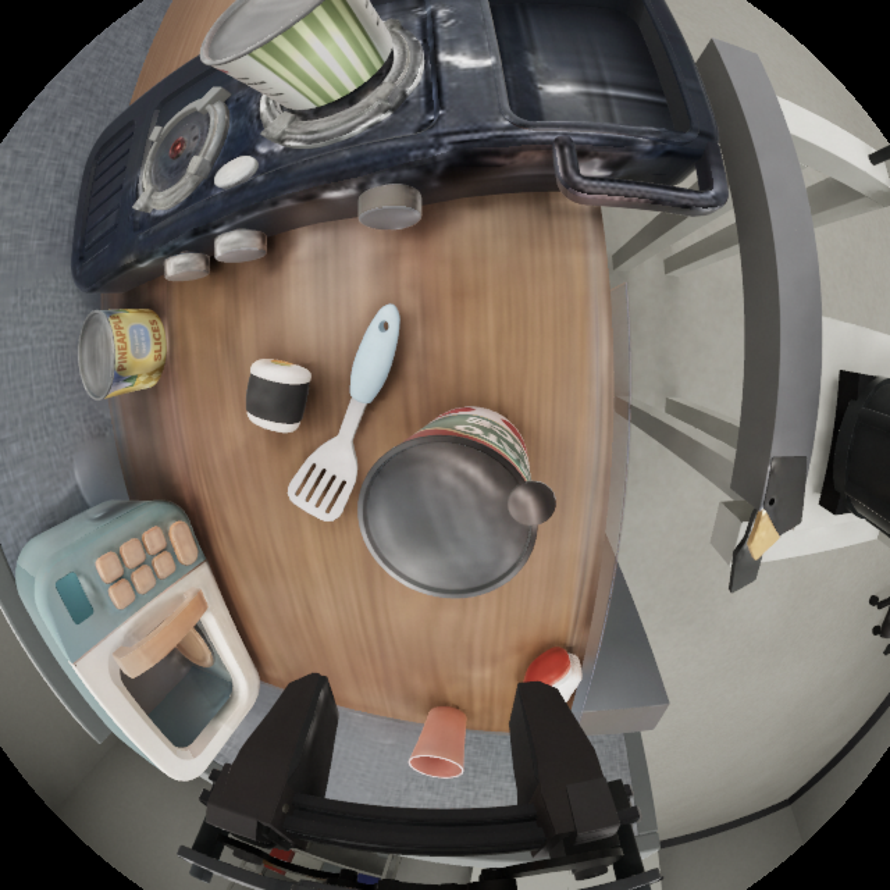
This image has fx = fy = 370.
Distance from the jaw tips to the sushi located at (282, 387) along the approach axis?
Roughly 105 mm
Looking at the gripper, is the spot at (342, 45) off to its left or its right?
Left
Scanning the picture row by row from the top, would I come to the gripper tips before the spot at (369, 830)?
Yes
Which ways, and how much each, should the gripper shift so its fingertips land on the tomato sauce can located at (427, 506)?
Right by 0 mm / up by 43 mm / forward by 49 mm
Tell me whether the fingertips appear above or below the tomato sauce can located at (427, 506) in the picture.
Below
